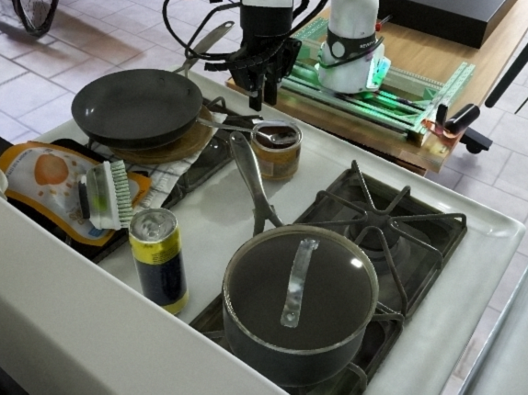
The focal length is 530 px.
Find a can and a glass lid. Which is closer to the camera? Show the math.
Can: at (163, 261), depth ≈ 60.7 cm
Glass lid: at (310, 301), depth ≈ 54.8 cm
Depths: 54.8 < 60.7
Closer to the camera: glass lid
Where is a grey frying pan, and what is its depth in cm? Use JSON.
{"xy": [145, 99], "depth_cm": 94.7}
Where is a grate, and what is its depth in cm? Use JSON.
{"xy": [399, 321], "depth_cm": 66.9}
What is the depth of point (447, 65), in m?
1.557
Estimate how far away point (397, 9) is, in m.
1.707
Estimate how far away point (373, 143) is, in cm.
129.2
